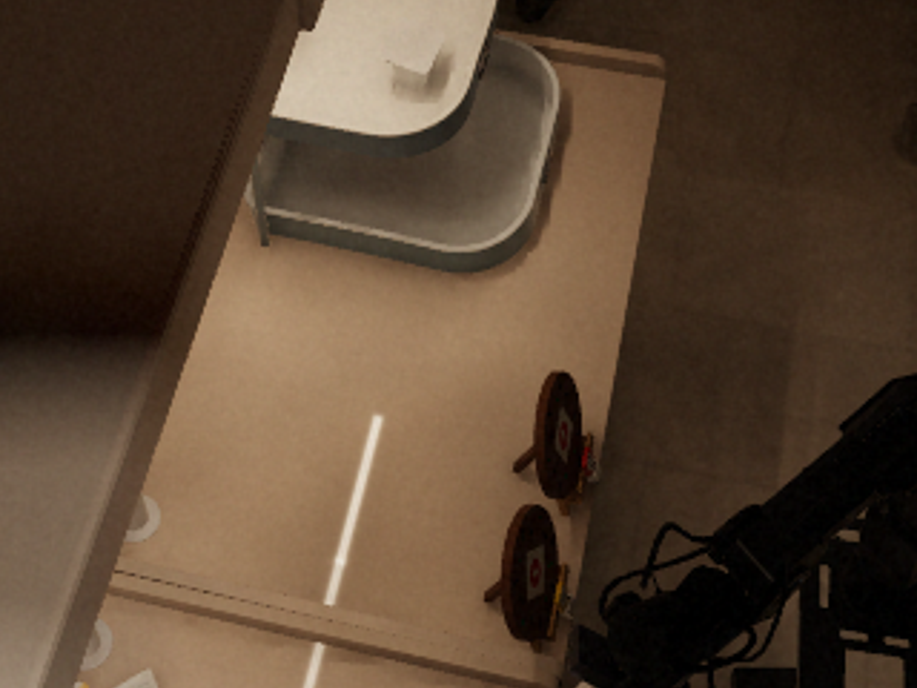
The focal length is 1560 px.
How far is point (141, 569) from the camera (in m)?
1.678
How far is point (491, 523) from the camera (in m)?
1.721
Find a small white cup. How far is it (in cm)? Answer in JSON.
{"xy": [416, 53], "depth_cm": 175.9}
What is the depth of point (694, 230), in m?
2.977
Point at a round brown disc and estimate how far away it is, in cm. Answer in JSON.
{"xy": [534, 577], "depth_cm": 157.9}
